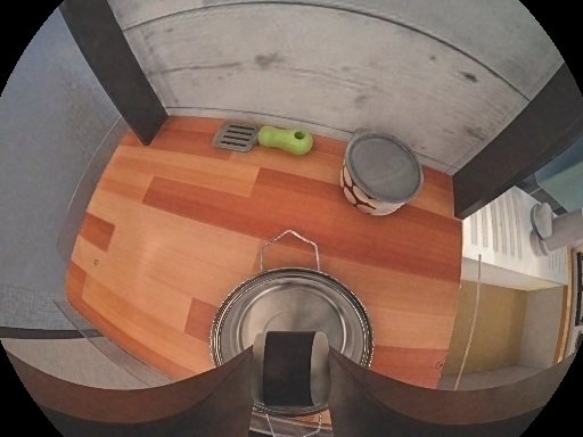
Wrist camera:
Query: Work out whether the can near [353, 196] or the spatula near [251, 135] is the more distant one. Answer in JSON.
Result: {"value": "spatula"}
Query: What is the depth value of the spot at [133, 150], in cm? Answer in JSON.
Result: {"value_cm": 19.2}
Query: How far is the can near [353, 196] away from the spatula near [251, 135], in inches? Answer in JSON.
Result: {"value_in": 4.2}
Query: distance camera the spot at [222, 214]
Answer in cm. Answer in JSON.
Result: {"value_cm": 16.7}
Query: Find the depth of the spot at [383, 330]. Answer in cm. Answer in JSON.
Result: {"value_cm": 13.8}
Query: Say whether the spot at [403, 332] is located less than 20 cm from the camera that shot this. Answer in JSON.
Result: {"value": true}
